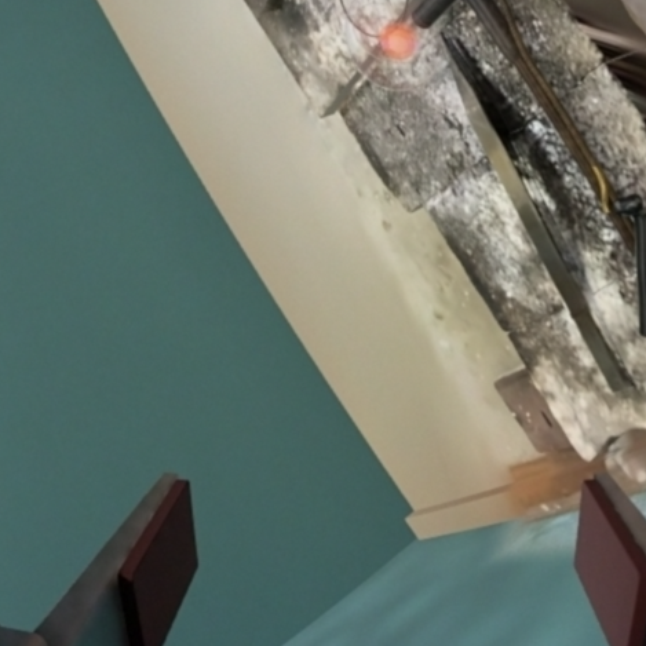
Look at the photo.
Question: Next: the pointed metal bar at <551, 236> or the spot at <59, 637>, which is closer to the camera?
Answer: The spot at <59, 637>.

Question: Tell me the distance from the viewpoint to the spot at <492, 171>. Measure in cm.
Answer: Around 41.8 centimeters.

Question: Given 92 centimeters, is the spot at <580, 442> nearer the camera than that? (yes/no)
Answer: Yes.

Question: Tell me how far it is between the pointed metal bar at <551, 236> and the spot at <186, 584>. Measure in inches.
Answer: Around 12.2 inches.

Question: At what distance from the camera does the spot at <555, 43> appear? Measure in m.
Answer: Around 0.350 meters.

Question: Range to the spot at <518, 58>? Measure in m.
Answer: Around 0.357 meters.

